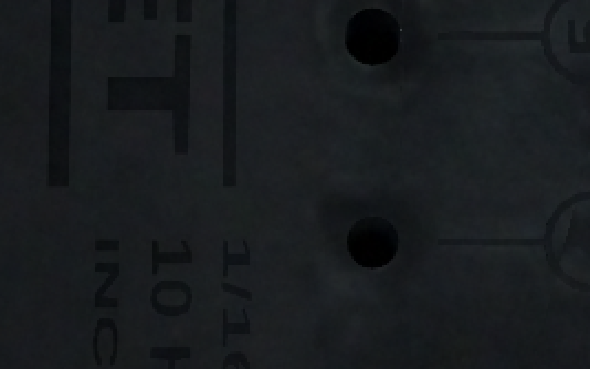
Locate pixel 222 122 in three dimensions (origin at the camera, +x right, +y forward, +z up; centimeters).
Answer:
(-0.6, 8.9, 0.5)

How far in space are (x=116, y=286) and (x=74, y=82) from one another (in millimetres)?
16

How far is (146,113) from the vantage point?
0.089m

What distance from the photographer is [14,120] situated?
8.9 centimetres

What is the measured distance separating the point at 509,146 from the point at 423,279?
1.2 centimetres

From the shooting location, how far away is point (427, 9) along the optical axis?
90 millimetres

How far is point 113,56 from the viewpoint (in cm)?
9.0

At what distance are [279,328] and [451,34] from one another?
0.087 ft

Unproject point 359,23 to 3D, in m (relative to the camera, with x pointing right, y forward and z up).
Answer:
(0.005, 0.092, 0.013)

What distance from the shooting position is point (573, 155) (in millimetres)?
89

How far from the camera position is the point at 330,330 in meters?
0.088

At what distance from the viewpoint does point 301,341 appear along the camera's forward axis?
0.289 ft

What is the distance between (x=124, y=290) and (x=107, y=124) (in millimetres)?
13

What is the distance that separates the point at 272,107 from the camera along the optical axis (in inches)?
3.51

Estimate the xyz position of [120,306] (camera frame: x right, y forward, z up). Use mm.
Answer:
(-13, 88, -9)

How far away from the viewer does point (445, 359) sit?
0.088 m
